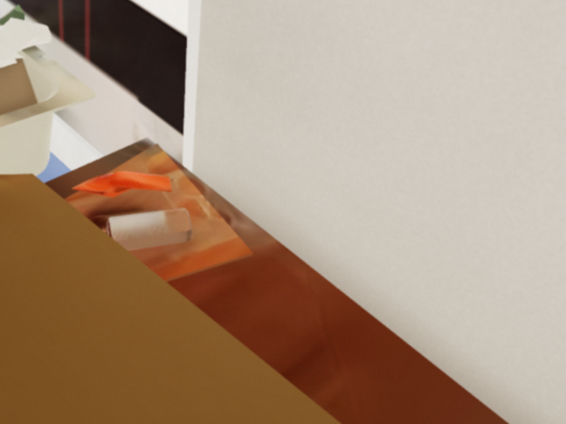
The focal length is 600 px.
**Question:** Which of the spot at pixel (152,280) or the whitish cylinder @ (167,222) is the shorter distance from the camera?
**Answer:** The spot at pixel (152,280).

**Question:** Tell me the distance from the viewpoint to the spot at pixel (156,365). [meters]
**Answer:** Approx. 0.251 m.

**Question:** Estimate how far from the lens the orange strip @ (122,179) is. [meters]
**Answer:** Approx. 0.468 m.

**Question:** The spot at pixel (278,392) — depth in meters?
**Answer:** Approx. 0.267 m.

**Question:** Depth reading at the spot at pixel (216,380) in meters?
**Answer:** Approx. 0.257 m.

